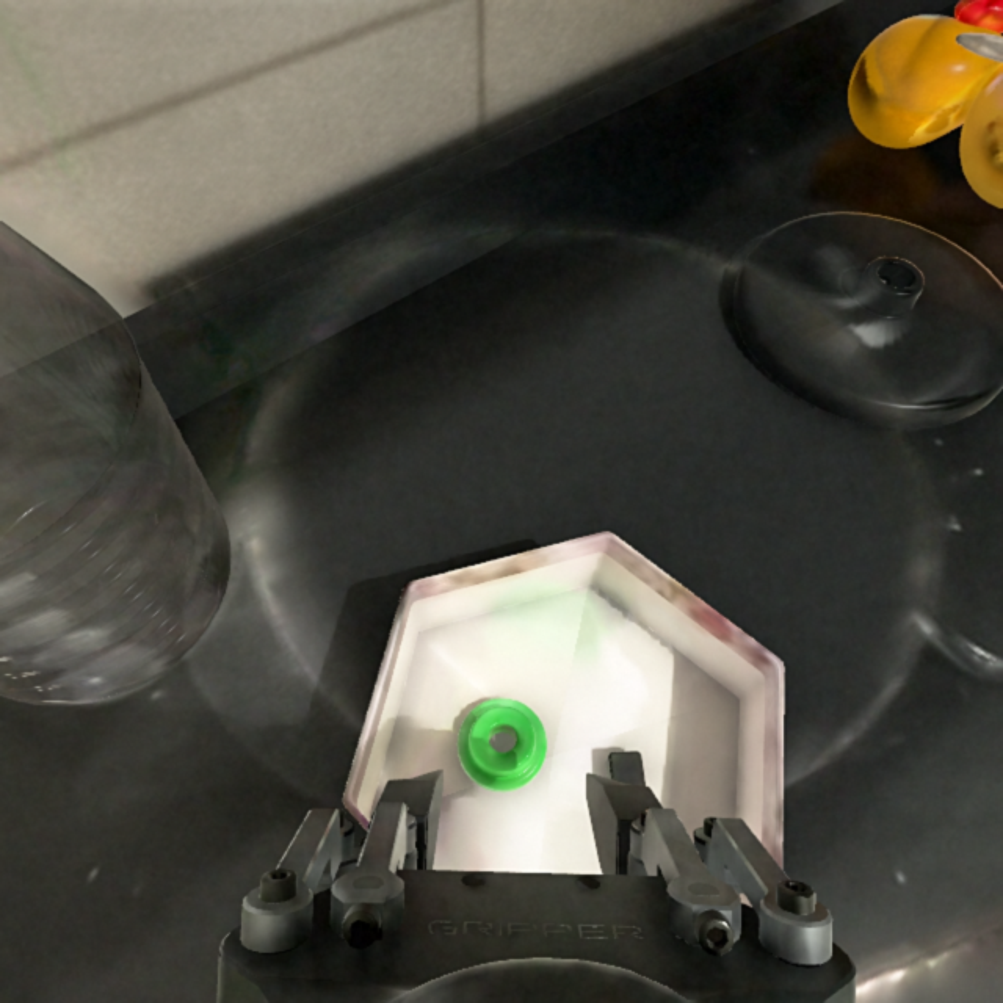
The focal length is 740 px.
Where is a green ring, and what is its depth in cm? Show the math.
Location: (497, 773)
Endpoints: (502, 698), (502, 791)
Apparent size = 791 - 698 = 93 px
Actual size ≈ 3.2 cm
Distance = focal length · actual size / apparent size = 740 · 3.2 / 93 = 25.5 cm
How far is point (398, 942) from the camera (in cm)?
10.9
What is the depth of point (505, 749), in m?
0.275
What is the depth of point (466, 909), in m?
0.120
